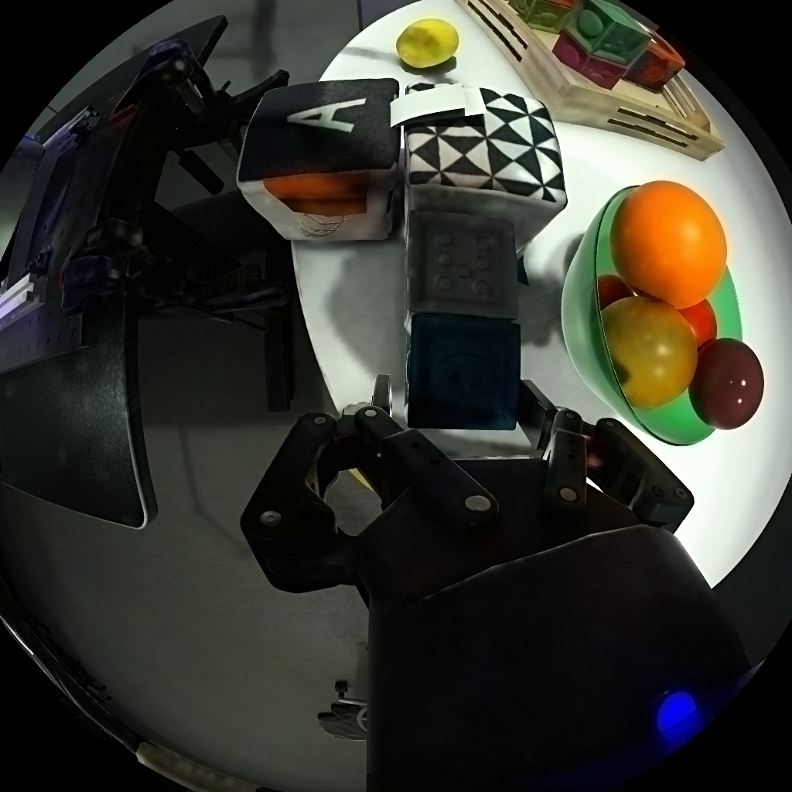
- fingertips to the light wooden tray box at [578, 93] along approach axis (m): 0.081
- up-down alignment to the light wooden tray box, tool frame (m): up 0.231
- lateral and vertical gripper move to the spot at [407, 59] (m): left 0.020, up 0.260
